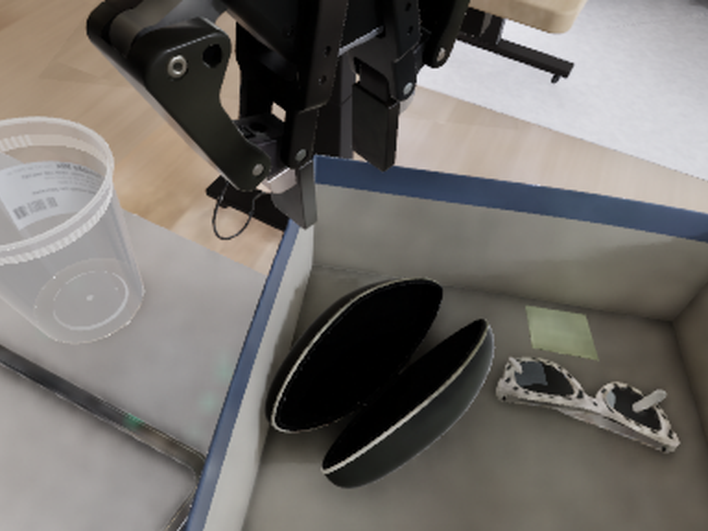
Give me the range from the camera to the spotted sunglasses near <648, 424>. [cm]
33.9 centimetres or so.
Depth comparison between the clear plastic tub near <4, 209> and the spot at <61, 30>: which is farther?
Looks like the spot at <61, 30>.
Give an estimate of the distance between the spotted sunglasses near <648, 424> and the clear plastic tub near <4, 209>. [cm]
About 47.4 centimetres, straight-line.
checking depth order, the spot at <646, 297> or the spot at <572, 126> nearer the camera?
I'd say the spot at <646, 297>.
